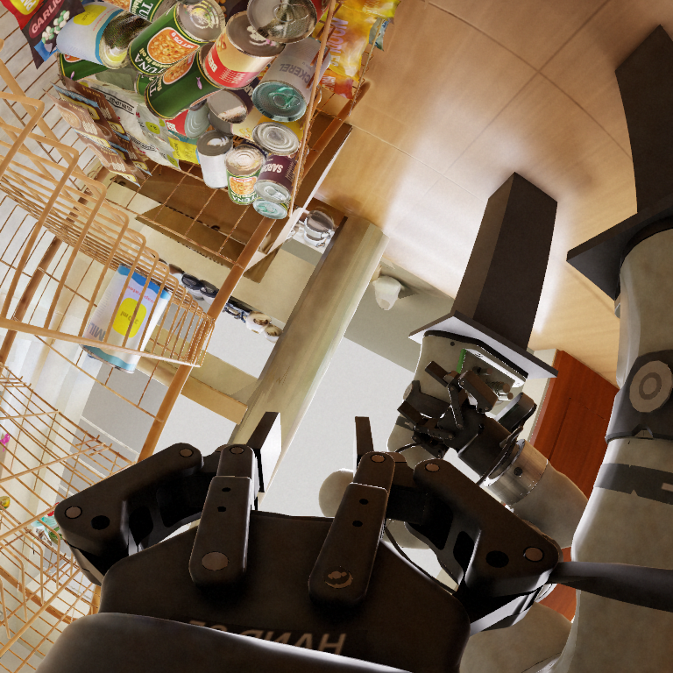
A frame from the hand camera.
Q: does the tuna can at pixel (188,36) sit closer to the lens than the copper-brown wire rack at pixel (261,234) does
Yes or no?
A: Yes
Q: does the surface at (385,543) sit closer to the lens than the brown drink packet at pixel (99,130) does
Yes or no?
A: Yes
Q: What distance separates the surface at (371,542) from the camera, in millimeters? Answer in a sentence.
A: The surface at (371,542) appears at a camera distance of 67 mm.
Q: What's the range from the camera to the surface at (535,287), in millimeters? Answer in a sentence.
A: From the lens, the surface at (535,287) is about 595 mm away.
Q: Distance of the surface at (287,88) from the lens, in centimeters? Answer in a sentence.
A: The estimated depth of the surface at (287,88) from the camera is 24.3 cm.
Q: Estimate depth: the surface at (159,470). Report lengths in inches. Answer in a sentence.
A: From the lens, the surface at (159,470) is about 3.7 in away.
